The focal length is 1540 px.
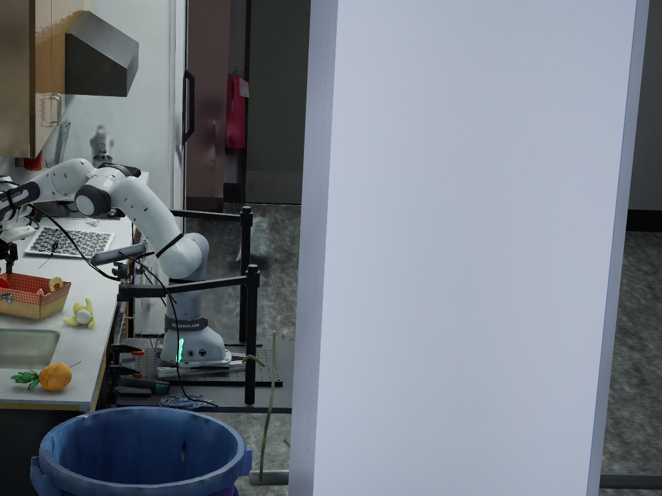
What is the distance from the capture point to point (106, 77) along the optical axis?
599.8 cm

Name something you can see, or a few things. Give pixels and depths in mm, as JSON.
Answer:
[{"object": "orange toy pineapple", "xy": [57, 376], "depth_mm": 4426}]

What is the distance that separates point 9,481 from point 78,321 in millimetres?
708

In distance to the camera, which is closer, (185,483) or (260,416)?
(185,483)

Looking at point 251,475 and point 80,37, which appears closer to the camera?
point 251,475

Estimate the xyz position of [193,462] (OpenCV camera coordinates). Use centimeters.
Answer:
(-39.3, 61.5, 440.5)

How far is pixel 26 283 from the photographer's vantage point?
5.23 m

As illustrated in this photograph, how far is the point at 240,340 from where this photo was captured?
5.14m

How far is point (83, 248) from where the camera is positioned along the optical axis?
19.383 feet

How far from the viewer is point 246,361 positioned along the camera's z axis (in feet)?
14.92

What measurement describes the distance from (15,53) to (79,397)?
1.28 m

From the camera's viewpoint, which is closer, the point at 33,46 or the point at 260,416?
the point at 33,46

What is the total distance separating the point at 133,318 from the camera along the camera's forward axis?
6.21 metres

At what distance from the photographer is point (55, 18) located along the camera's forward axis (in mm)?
5617

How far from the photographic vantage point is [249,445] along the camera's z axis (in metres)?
6.39

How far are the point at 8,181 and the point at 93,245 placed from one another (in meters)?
1.00

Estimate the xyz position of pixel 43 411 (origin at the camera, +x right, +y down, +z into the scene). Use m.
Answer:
(-0.825, 0.471, 4.423)

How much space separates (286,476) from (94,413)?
30.69 inches
